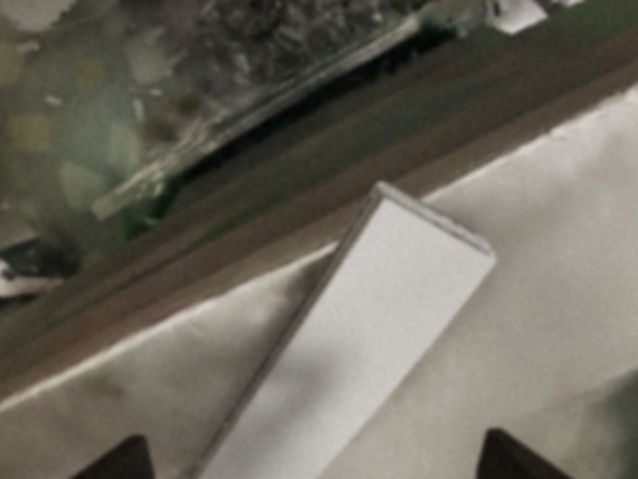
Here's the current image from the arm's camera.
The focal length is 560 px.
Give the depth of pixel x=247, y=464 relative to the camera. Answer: Around 184 mm.
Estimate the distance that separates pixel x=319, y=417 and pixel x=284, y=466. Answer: Roughly 28 mm.
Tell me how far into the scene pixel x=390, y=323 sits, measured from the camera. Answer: About 155 mm from the camera.
